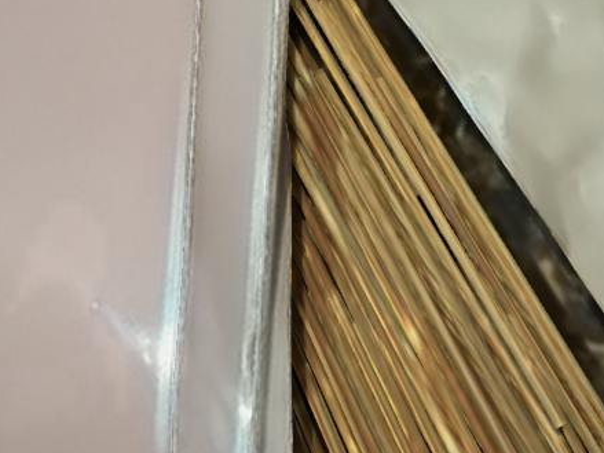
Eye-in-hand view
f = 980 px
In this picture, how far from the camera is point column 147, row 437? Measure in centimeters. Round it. 26
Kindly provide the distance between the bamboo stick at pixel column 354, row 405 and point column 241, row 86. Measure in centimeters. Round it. 10
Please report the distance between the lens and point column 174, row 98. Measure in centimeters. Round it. 29
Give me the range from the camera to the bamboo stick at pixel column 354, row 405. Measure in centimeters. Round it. 29
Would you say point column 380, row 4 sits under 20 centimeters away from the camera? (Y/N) N
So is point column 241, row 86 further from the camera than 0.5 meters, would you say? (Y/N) N
